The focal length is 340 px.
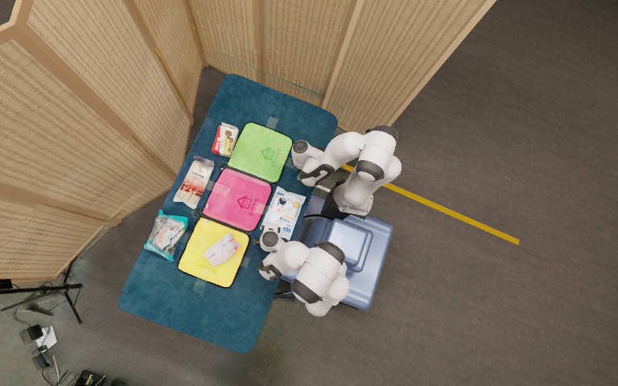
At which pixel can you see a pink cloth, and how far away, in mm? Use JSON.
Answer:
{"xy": [243, 199], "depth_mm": 1823}

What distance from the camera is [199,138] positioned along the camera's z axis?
1.87 meters

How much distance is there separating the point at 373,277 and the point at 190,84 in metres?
1.84

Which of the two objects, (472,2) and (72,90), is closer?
(72,90)

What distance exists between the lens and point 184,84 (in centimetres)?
230.9

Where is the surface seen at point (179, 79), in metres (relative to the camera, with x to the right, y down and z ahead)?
(-0.832, -0.733, 2.195)

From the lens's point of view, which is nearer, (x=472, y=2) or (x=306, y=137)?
(x=472, y=2)

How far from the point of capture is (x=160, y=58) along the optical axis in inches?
72.63

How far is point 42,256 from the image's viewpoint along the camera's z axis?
1886 mm

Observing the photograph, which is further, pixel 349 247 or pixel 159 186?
pixel 159 186

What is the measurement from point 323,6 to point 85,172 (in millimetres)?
1386

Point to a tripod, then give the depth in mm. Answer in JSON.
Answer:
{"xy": [6, 285], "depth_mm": 1506}

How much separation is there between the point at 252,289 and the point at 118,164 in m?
0.93

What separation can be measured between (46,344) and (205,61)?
2221mm

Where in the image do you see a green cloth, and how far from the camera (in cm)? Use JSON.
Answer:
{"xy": [254, 145], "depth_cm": 189.9}

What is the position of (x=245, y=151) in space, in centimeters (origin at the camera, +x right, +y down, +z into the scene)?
(-34.9, -22.9, 188.5)

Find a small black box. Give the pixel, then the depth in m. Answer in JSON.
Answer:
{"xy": [36, 331], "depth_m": 2.116}

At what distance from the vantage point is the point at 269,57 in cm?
222.6

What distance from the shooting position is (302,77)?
7.531 feet

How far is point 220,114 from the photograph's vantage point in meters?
1.92

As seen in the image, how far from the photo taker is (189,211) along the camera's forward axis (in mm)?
1779

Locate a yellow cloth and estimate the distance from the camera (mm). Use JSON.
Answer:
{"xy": [224, 276], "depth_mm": 1724}
